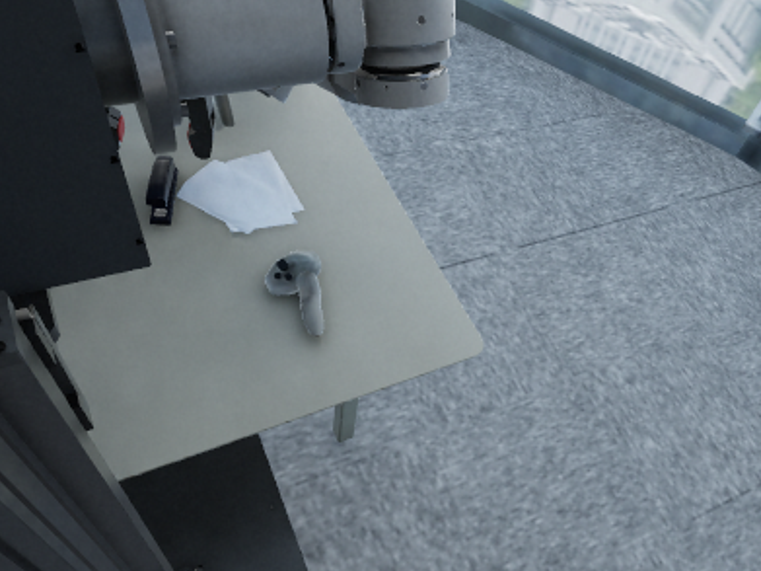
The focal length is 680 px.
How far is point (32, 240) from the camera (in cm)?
49.6
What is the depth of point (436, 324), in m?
1.088
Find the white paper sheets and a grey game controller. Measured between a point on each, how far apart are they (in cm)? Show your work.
White paper sheets: pixel (261, 201), depth ≈ 114.0 cm
Grey game controller: pixel (292, 277), depth ≈ 104.6 cm
Gap in the image plane ≈ 15.9 cm
Depth gap = 114.0 - 104.6 = 9.4 cm
Total distance = sqrt(gap in the image plane^2 + depth gap^2) = sqrt(15.9^2 + 9.4^2) = 18.5 cm
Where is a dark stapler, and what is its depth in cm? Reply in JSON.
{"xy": [162, 191], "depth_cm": 104.4}
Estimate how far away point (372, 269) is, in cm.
111.7
